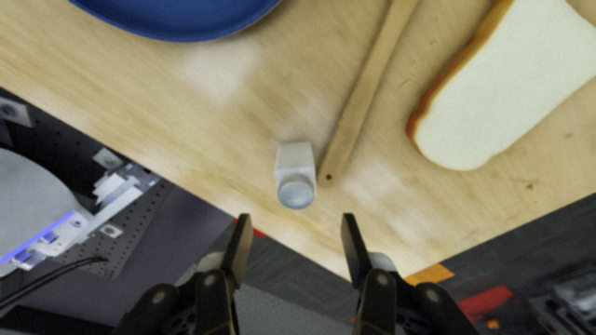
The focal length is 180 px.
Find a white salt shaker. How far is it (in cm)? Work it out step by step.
Position in the image: (288, 159)
Edges: (273, 170), (314, 168)
Size in pixels = sqrt((314 - 273)^2 + (170 - 168)^2) = 41 px
True size: about 3.5 cm
Depth = focal length * true size / size in pixels = 180 * 3.5 / 41 = 15.4 cm
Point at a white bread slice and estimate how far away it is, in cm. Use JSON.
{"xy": [492, 86], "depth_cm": 14.6}
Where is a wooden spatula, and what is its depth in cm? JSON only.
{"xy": [386, 33], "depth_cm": 13.8}
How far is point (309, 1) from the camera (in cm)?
13.4
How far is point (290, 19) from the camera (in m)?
0.139
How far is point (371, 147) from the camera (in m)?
0.196
